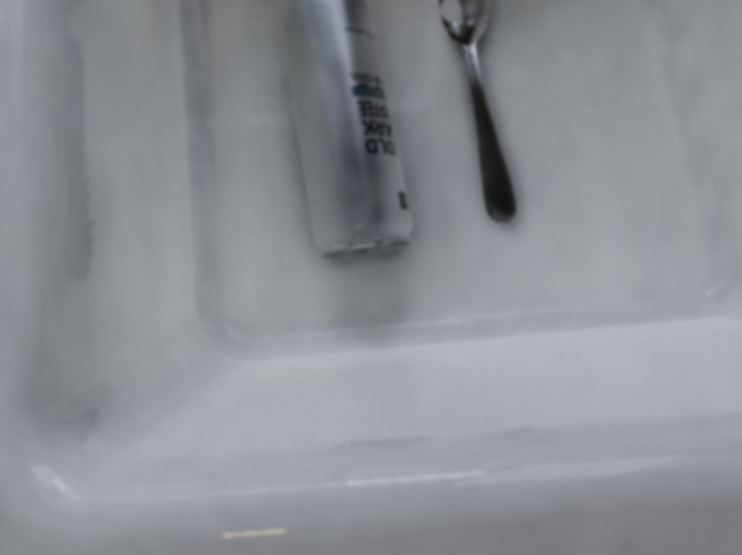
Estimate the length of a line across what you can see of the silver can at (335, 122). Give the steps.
Real size ≈ 5.4 cm
Edges: (299, 130), (390, 112)
Apparent size = sqrt((390 - 299)^2 + (130 - 112)^2) = 93 px
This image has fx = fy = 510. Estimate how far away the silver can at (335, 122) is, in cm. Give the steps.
Distance = focal length * real size / apparent size = 510 * 5.4 / 93 = 29.6 cm
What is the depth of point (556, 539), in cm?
12.2
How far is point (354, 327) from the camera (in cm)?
31.5
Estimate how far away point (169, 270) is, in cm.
26.4
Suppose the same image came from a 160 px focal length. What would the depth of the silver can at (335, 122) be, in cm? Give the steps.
Distance = focal length * real size / apparent size = 160 * 5.4 / 93 = 9.3 cm
